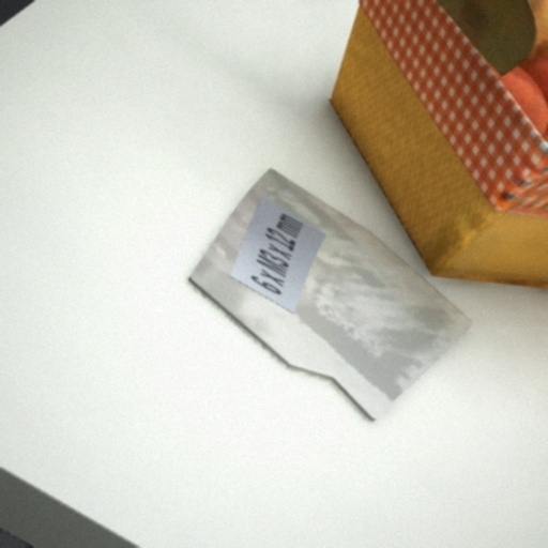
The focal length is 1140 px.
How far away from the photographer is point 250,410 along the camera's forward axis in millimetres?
444

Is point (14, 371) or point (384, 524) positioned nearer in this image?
point (14, 371)

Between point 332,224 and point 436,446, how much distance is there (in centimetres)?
13.4

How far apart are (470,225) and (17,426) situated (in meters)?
0.26

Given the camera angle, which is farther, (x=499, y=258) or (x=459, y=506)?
(x=499, y=258)

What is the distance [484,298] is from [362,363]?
125 mm

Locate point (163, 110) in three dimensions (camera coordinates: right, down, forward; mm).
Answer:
(-55, -81, 570)

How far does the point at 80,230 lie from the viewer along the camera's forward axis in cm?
47.1

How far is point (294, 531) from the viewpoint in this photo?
1.346 feet

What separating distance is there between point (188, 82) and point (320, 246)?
0.12 m

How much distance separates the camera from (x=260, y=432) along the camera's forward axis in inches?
17.24

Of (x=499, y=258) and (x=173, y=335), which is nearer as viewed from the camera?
(x=173, y=335)

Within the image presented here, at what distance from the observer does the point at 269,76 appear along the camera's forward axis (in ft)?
2.15

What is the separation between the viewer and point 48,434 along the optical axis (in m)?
0.39

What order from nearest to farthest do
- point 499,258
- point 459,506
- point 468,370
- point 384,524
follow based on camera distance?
1. point 384,524
2. point 459,506
3. point 468,370
4. point 499,258

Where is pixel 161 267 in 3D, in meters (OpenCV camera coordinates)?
(-0.047, -0.003, 0.480)

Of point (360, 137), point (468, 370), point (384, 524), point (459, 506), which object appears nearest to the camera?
point (384, 524)

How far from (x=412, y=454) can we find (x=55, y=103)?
227 mm

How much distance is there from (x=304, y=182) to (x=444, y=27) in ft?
0.34

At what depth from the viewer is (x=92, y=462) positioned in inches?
15.19

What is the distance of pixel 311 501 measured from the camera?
425 millimetres

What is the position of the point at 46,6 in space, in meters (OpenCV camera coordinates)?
(-0.116, -0.137, 0.585)

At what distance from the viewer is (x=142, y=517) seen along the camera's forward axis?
0.38m
